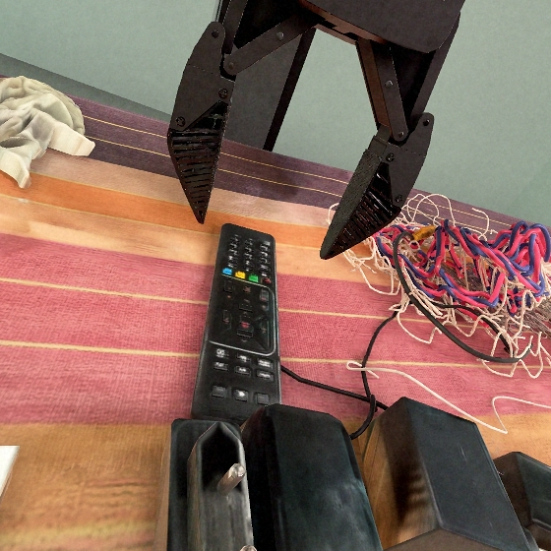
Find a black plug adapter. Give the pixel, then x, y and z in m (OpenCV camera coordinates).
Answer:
(203,491), at (-0.023, 0.068, 0.118)

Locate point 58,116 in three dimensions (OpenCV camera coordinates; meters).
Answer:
(-0.190, -0.139, 0.324)

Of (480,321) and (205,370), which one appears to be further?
(480,321)

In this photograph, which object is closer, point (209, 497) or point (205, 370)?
point (209, 497)

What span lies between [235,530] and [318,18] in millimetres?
200

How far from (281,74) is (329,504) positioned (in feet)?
1.98

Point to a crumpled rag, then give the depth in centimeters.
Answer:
[17,108], 30.1 centimeters

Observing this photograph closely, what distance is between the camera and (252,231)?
313 mm

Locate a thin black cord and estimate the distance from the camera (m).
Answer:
[357,434], 0.199 m

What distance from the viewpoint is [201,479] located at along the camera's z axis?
0.395 feet

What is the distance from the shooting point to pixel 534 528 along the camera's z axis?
0.18 m

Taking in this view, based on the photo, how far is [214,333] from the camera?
218mm

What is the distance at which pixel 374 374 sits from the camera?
244 millimetres

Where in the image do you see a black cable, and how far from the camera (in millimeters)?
(419, 235), 370 millimeters

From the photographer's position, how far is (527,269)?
0.977ft

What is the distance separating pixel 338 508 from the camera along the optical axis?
0.14 metres

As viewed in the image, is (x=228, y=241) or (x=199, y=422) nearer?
(x=199, y=422)

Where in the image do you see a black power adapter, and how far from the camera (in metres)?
[459,510], 0.150 metres

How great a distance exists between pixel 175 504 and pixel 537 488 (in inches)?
7.35

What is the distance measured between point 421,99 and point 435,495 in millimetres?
183

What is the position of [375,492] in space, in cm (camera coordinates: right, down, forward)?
(4.9, 10.6, 18.1)

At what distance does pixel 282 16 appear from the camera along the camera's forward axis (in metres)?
0.17
